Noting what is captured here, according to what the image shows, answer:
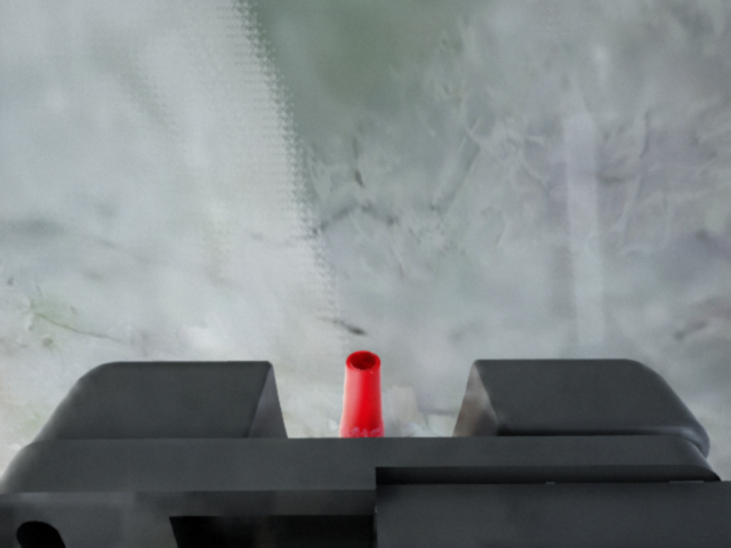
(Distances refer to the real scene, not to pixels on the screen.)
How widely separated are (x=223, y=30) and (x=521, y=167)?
0.115 meters

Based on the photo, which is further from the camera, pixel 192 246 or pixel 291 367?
pixel 291 367

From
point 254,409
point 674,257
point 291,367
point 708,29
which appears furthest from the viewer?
point 291,367

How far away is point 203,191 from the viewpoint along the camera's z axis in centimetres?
19.7

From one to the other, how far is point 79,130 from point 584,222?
198 mm

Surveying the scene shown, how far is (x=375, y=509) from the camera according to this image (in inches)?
1.49

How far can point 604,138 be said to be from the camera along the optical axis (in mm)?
168

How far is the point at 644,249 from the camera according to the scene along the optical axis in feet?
0.600

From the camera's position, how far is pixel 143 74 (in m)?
0.179

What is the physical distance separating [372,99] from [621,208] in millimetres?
98

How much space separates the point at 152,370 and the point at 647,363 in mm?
210

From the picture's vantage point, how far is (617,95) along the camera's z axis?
16.1 cm

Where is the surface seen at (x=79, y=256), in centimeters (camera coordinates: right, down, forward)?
(-12.8, -0.8, 21.9)

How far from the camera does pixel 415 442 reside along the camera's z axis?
4.1cm

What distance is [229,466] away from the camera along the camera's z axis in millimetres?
38

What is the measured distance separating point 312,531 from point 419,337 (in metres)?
0.174

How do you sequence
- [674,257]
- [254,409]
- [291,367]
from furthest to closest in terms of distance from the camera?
[291,367], [674,257], [254,409]

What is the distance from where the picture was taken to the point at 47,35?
17.8 cm

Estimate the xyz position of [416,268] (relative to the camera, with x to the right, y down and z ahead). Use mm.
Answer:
(21, -2, 199)

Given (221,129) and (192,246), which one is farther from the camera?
(192,246)

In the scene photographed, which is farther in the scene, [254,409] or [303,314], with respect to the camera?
[303,314]

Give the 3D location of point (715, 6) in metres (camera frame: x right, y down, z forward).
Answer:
(0.105, -0.081, 0.147)

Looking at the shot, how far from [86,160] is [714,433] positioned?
11.48 inches
